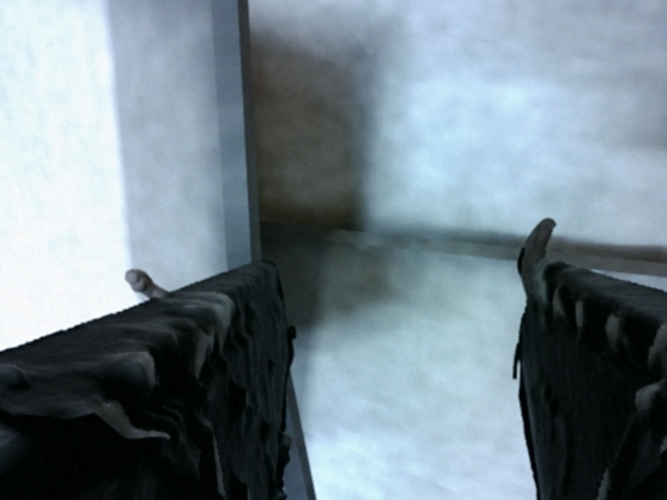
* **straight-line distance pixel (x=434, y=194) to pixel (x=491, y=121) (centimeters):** 1.4
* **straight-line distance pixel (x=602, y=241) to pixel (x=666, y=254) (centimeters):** 0.8
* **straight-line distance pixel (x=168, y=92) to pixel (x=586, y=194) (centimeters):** 5.5
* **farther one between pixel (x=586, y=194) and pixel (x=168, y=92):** pixel (x=586, y=194)
